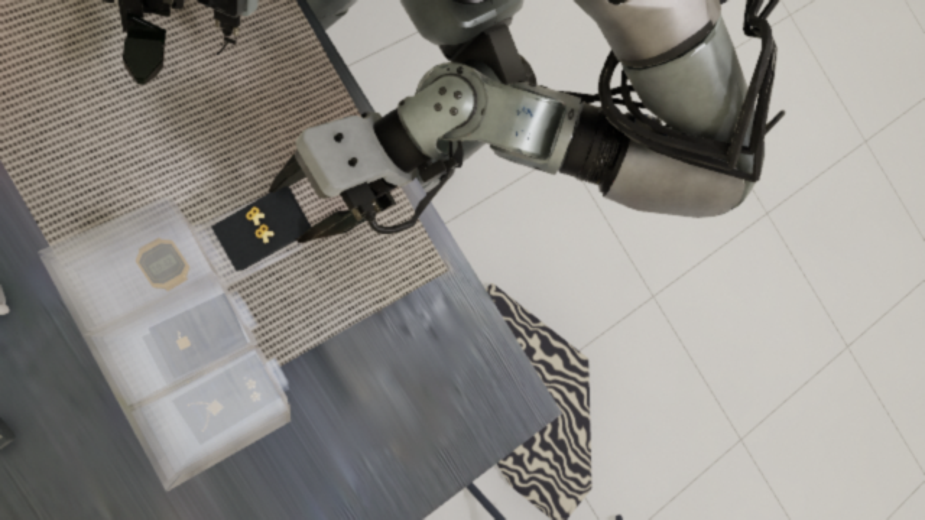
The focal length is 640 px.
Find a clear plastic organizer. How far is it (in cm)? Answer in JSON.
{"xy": [191, 379], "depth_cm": 44.9}
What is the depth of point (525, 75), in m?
0.742
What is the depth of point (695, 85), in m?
0.394
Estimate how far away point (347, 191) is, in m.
0.453
